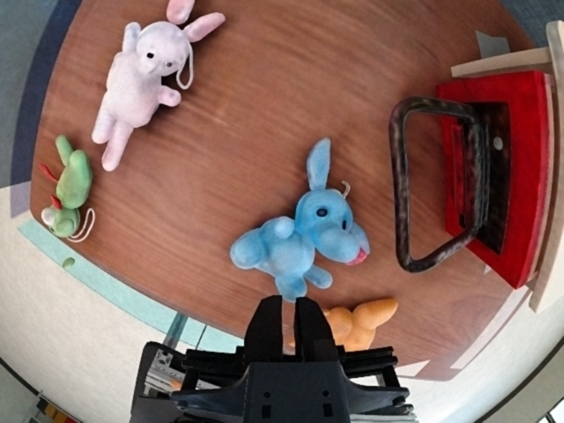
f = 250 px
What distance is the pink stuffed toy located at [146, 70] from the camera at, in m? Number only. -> 0.106
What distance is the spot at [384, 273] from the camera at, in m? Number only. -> 0.180
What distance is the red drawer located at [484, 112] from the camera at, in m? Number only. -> 0.095
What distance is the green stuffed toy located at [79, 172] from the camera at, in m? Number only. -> 0.130
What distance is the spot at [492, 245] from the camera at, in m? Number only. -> 0.110
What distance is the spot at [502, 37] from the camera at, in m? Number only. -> 0.113
